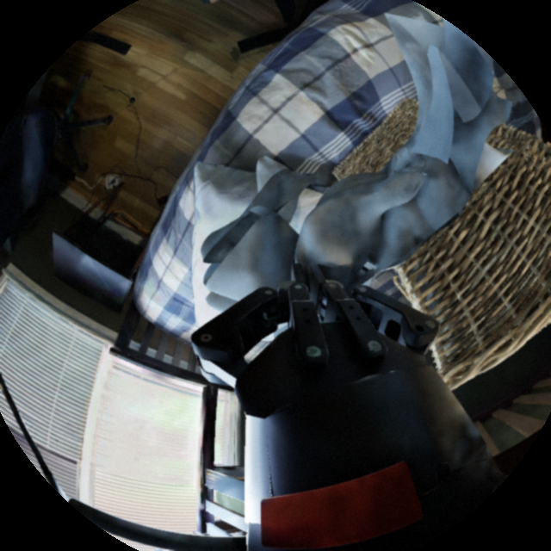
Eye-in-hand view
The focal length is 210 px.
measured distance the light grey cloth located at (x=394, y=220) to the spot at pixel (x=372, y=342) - 93 mm
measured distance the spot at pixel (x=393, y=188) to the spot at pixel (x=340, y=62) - 437 mm
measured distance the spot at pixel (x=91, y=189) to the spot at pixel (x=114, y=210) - 258 mm
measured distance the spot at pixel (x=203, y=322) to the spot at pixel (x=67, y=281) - 853 mm
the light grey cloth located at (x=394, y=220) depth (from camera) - 128 mm
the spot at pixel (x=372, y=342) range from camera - 78 mm
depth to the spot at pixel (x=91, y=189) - 1040 mm
